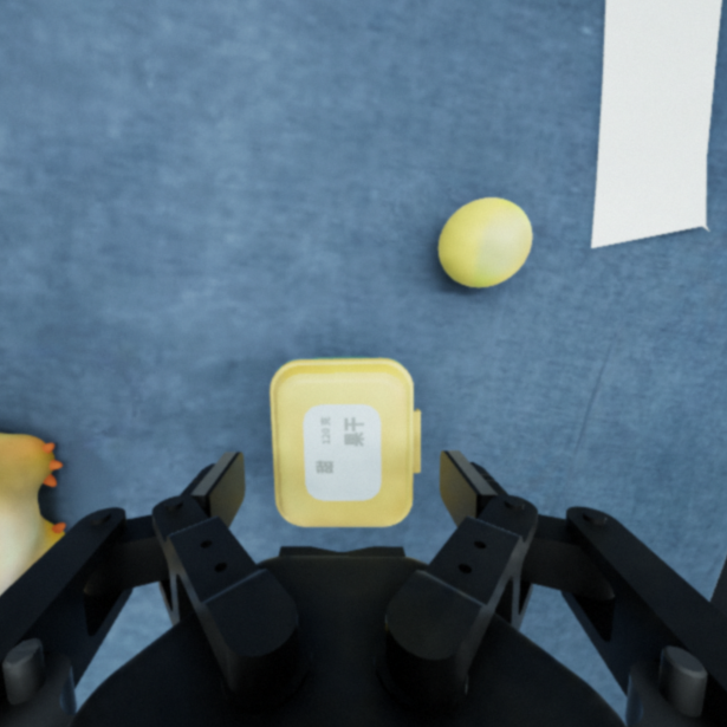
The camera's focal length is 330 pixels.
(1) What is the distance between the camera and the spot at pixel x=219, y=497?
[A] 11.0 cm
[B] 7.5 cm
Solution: [A] 11.0 cm
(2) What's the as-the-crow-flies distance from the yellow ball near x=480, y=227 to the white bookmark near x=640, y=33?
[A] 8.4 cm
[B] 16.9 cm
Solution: [B] 16.9 cm
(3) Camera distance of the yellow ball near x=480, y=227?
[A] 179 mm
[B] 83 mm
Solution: [A] 179 mm
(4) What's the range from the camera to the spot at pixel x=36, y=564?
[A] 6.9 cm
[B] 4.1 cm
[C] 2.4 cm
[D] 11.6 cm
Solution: [A] 6.9 cm
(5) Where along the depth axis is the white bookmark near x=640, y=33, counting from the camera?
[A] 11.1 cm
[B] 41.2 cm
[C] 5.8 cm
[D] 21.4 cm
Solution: [D] 21.4 cm
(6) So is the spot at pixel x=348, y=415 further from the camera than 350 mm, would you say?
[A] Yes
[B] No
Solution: [B] No
